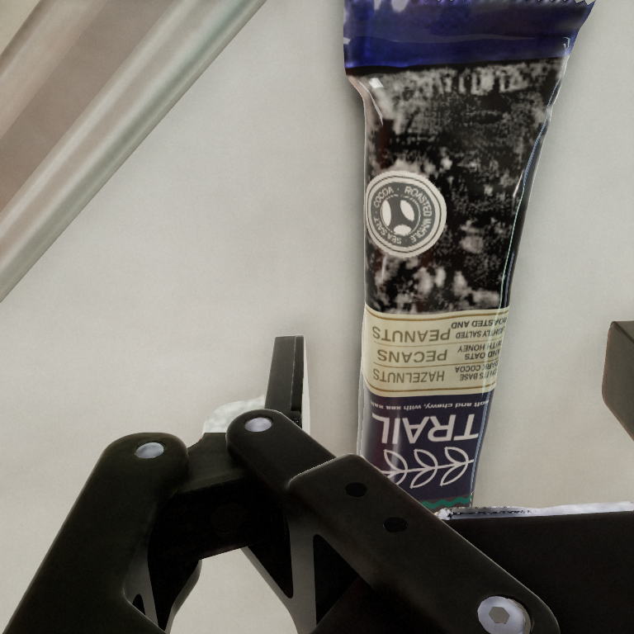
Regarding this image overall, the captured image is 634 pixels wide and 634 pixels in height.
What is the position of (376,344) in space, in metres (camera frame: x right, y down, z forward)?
(0.014, 0.007, 0.165)

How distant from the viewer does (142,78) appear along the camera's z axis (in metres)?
0.144

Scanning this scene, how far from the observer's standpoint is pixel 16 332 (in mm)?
182

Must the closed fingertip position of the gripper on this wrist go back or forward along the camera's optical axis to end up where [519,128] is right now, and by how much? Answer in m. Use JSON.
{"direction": "back", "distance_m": 0.033}

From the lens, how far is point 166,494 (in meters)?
0.108

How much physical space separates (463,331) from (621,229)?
0.048 meters

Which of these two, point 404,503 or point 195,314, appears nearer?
point 404,503

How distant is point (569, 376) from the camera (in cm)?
19.3

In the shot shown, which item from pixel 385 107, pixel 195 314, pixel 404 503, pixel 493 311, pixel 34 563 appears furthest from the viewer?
pixel 34 563

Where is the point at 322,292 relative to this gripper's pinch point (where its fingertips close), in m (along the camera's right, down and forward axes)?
(-0.032, -0.014, 0.004)

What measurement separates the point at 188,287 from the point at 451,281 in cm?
6.6

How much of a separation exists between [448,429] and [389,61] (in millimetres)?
91

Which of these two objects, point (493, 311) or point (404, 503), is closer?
point (404, 503)

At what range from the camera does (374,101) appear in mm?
138

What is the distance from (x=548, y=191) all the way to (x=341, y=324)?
0.061 meters

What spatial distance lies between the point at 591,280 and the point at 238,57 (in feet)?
0.337

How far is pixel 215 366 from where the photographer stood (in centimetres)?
18.9

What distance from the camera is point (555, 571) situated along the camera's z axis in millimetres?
89

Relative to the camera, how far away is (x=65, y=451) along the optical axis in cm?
20.4

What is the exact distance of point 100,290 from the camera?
17.6 centimetres

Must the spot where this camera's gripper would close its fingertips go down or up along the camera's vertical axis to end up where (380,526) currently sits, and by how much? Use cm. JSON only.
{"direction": "down", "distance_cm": 1.9}

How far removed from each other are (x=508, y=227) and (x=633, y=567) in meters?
0.079

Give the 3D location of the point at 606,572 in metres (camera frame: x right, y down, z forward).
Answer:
(0.037, 0.033, 0.088)

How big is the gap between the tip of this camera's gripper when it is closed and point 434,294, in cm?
2.3

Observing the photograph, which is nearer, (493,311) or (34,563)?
(493,311)

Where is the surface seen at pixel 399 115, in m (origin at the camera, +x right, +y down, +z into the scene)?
(0.017, -0.040, 0.138)

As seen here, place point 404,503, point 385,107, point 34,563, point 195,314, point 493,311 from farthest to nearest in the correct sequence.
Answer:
point 34,563 → point 195,314 → point 493,311 → point 385,107 → point 404,503
